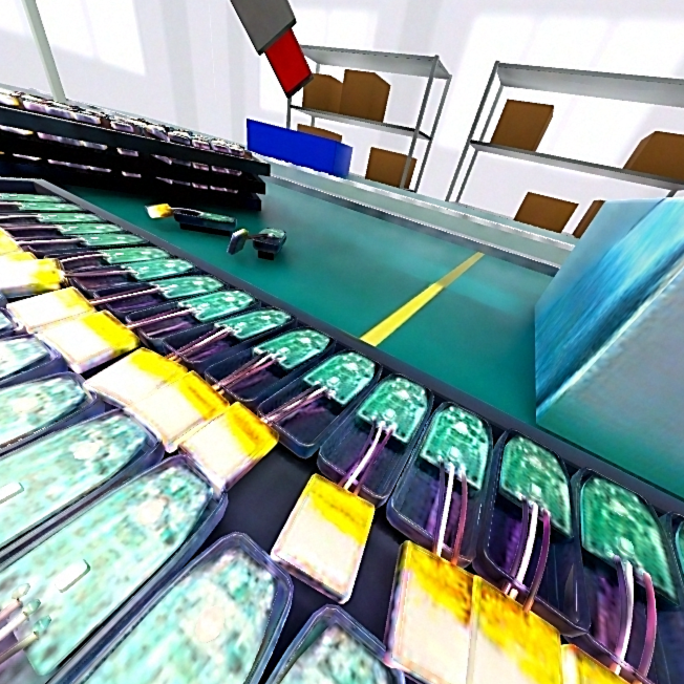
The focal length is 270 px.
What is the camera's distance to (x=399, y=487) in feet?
0.200

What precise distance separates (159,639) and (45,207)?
0.228 metres

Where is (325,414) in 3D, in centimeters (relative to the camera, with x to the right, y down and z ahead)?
(-0.5, 2.3, 8.2)

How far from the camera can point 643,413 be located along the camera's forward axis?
91 mm

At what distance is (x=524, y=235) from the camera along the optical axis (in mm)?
719

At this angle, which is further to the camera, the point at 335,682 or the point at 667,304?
the point at 667,304

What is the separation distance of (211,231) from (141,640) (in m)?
0.258

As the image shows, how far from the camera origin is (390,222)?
1.577ft

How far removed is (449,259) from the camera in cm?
34.0

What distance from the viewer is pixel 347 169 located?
1.425 metres

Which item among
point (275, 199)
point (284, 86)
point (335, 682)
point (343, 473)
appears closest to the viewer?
point (335, 682)

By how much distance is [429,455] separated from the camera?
2.74 inches

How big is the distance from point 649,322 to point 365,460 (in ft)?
0.330

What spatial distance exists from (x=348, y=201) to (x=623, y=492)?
1.773 ft

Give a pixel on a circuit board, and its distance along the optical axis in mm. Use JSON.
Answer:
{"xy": [525, 638], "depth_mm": 41}

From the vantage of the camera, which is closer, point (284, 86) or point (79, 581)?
point (79, 581)

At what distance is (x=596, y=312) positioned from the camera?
0.374 feet

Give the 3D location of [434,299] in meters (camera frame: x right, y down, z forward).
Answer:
(0.077, -0.033, 0.216)
